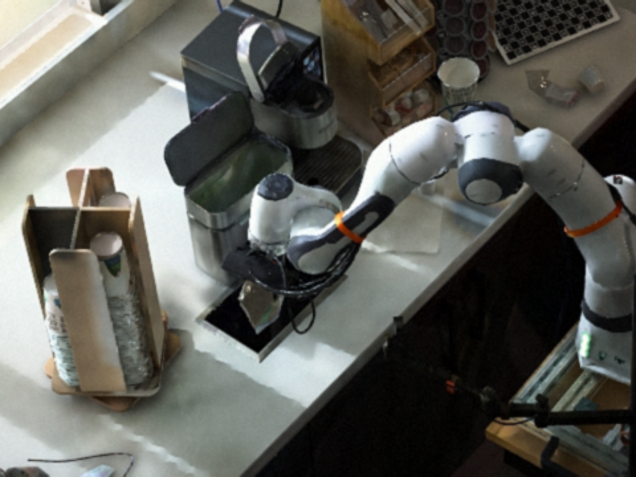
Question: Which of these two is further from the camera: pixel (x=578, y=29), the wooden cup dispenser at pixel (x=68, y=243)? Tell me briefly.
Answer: Pixel (x=578, y=29).

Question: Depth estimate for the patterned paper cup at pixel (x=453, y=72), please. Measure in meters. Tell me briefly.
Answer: 4.58 meters, roughly.

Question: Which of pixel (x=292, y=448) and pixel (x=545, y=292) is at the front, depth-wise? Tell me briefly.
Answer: Pixel (x=292, y=448) is closest.

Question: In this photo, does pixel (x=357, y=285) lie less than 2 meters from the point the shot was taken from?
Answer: No

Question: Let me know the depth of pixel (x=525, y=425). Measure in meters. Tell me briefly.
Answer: I'd estimate 4.31 meters.

